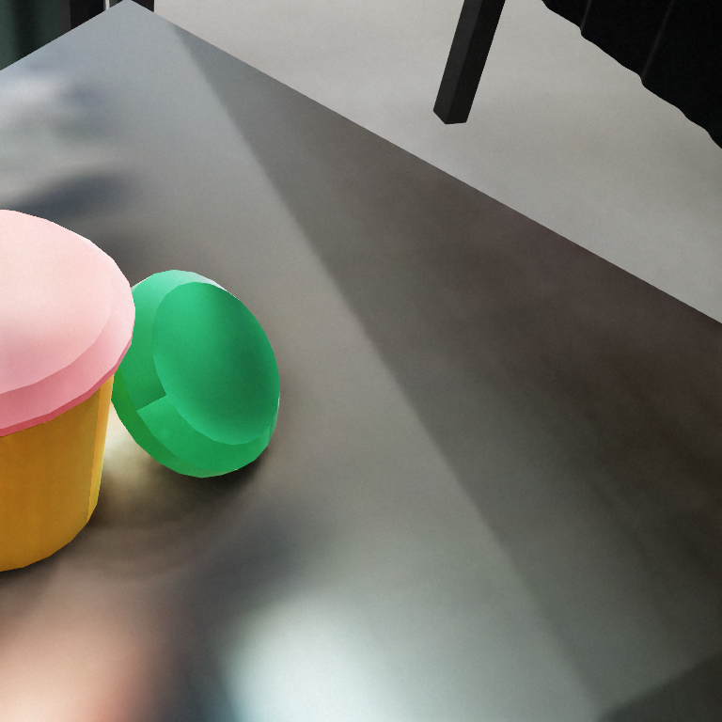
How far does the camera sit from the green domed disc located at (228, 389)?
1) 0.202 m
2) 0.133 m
1) 0.202 m
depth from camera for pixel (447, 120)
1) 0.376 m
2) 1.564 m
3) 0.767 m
2) 1.564 m
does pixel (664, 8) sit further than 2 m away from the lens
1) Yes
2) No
2) No
